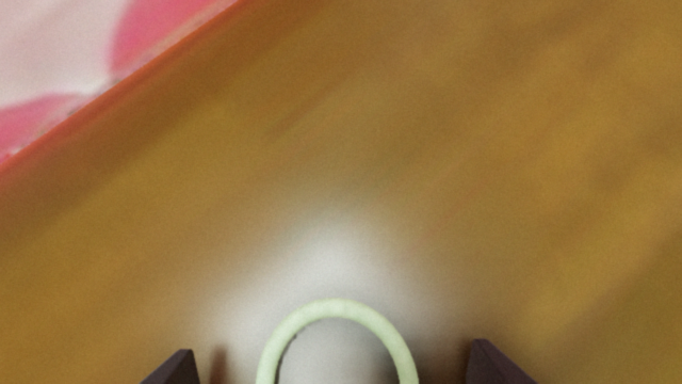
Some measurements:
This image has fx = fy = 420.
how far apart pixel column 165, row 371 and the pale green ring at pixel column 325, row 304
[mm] 40mm
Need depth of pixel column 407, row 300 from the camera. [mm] 113mm
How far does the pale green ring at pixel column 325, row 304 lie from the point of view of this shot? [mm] 107mm
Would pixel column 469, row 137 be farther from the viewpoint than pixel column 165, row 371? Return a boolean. True
